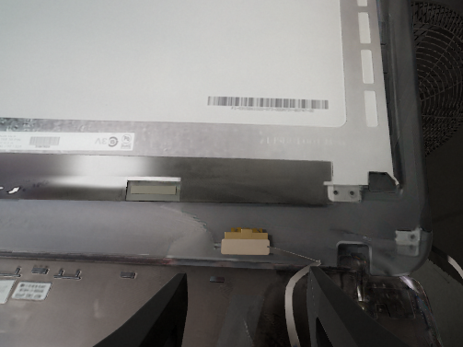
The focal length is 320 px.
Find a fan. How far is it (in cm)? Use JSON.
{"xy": [436, 100], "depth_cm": 82.3}
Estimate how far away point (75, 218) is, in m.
0.152
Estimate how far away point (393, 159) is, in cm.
16.7
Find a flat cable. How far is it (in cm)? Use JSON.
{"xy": [296, 277], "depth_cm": 14.3}
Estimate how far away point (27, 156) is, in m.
0.155
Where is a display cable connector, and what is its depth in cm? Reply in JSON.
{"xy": [254, 241], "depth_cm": 14.9}
